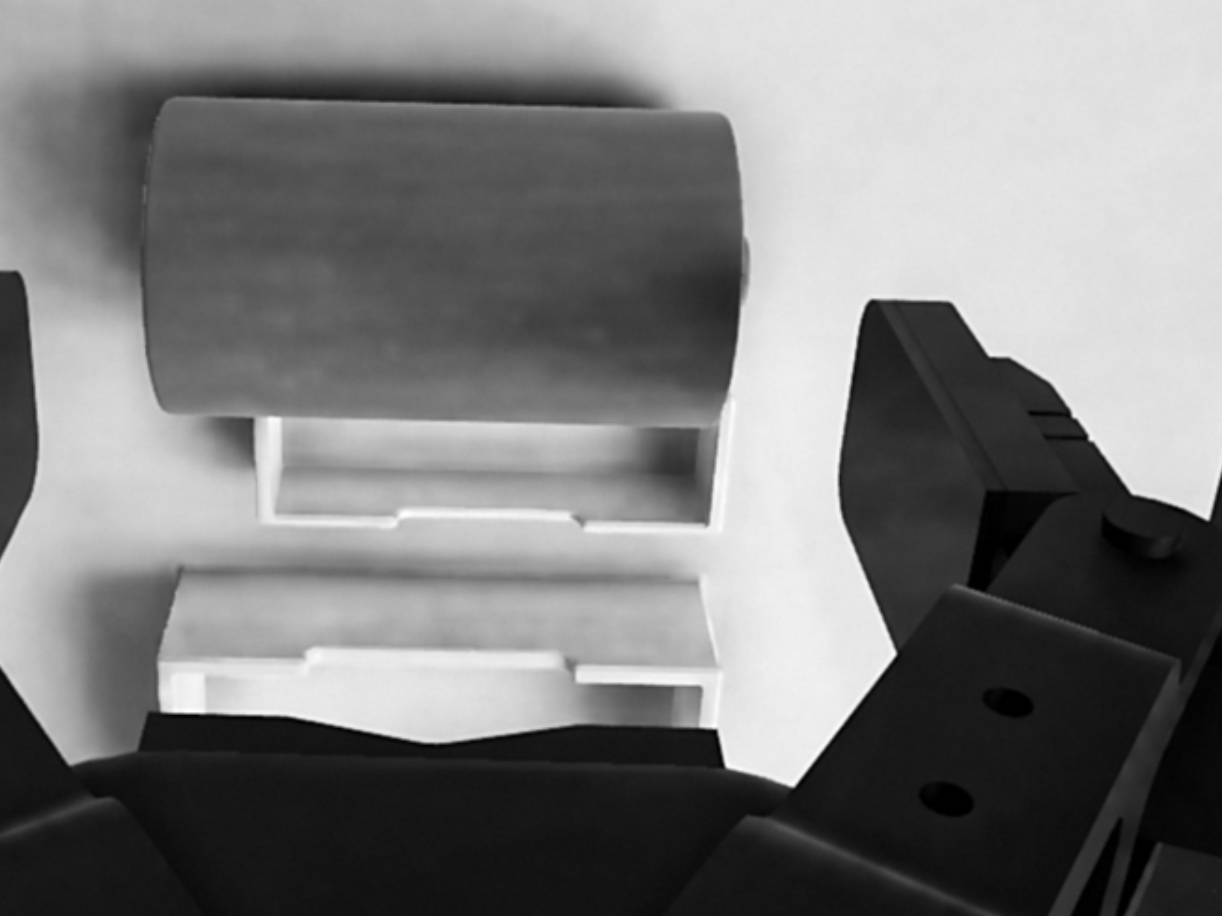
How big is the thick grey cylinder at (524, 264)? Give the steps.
Real span ≈ 5.8 cm
Opposite edges: (142, 255), (749, 270)
Span in pixels = √((749 − 142)² + (270 − 255)²) = 607 px
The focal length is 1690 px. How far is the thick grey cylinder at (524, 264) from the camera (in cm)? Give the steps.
Depth = focal length × real span ÷ span in pixels = 1690 × 5.8 ÷ 607 = 16.1 cm
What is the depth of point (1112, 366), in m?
0.20
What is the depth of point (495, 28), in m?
0.18
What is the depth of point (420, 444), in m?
0.20
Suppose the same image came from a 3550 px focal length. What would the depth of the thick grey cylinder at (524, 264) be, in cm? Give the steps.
Depth = focal length × real span ÷ span in pixels = 3550 × 5.8 ÷ 607 = 33.9 cm
